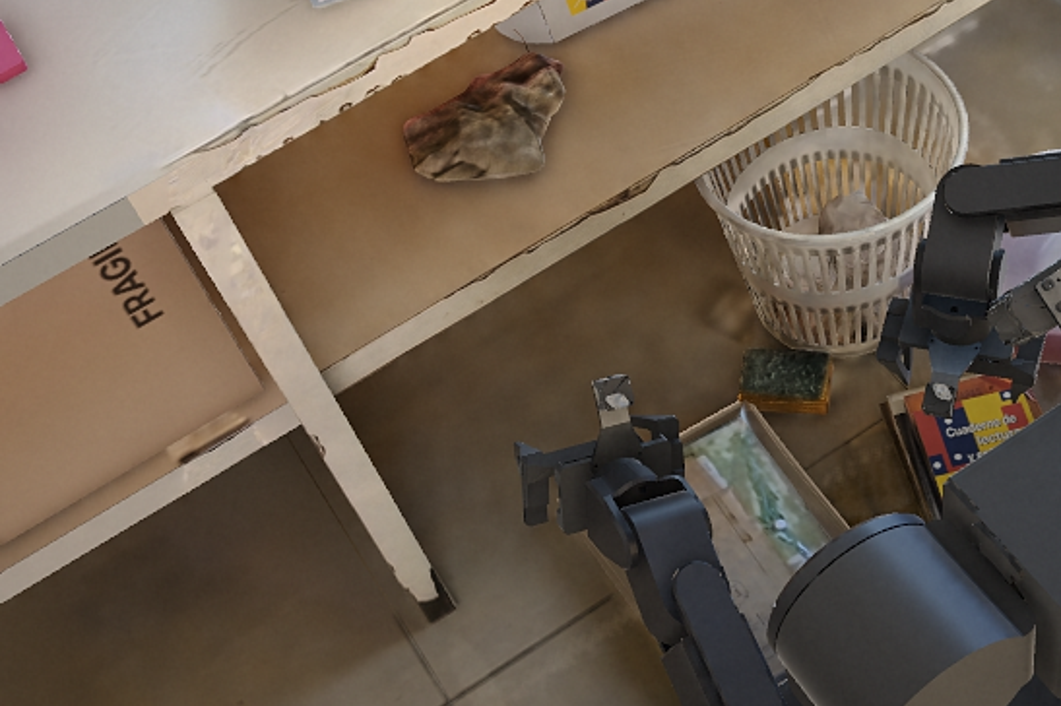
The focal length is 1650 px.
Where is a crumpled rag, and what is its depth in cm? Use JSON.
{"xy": [514, 113], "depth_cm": 162.0}
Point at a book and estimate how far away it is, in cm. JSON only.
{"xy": [933, 514], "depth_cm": 170.0}
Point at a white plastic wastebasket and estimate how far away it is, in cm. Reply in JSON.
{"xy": [765, 286], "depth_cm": 178.6}
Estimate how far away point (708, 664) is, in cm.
124.4
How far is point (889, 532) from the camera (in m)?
0.957
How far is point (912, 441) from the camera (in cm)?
175.4
